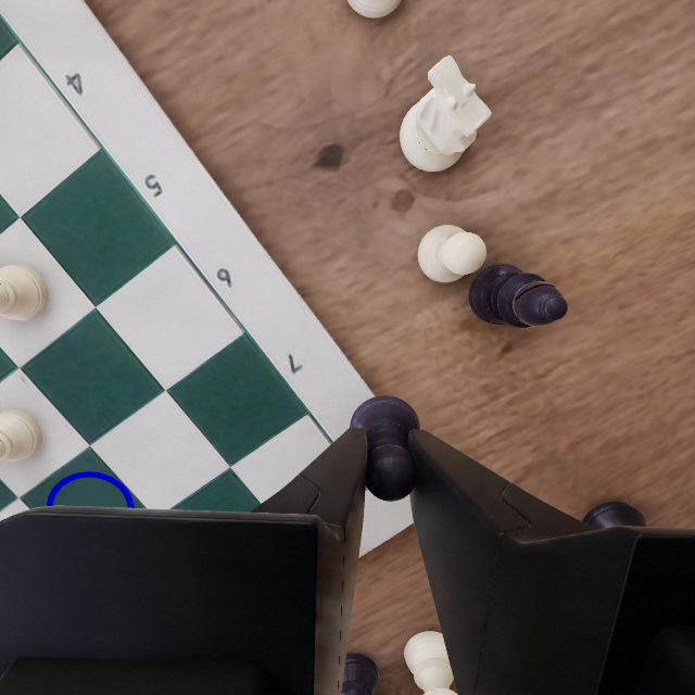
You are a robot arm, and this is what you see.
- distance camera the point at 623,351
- Around 0.160 metres.
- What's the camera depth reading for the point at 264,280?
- Around 0.152 metres.
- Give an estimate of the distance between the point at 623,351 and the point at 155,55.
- Around 0.194 metres.
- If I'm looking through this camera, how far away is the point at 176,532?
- Around 0.035 metres.
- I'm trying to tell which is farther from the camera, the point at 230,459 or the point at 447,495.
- The point at 230,459.
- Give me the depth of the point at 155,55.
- Around 0.140 metres.
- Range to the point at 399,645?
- Around 0.188 metres.
